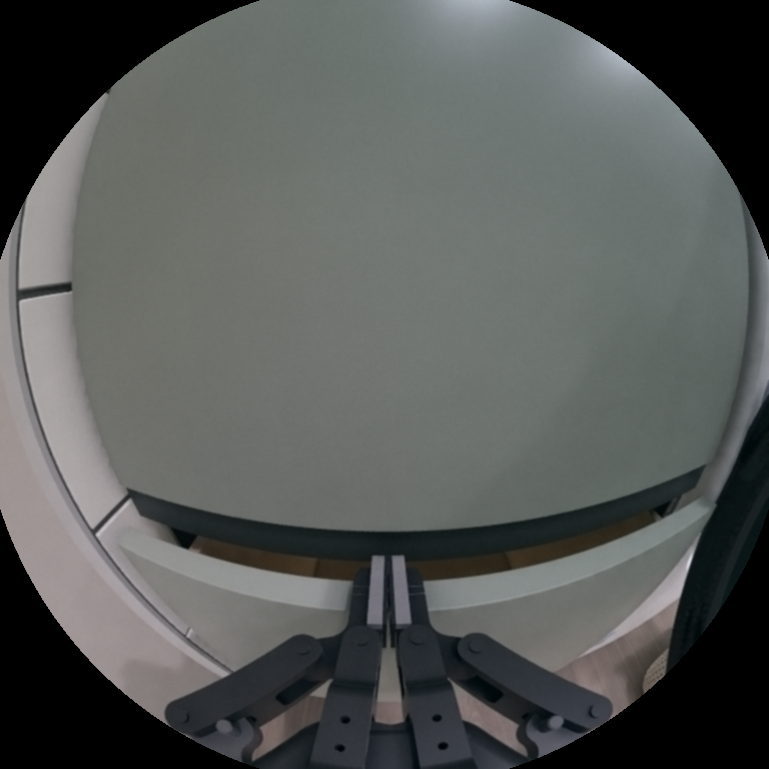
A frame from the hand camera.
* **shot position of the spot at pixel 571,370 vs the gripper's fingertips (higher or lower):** higher
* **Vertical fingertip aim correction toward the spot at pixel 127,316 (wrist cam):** up
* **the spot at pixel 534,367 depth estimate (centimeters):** 8.8
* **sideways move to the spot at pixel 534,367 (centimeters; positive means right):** 5.1
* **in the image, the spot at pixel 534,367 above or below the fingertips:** above
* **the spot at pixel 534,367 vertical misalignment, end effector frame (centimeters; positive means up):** 9.0
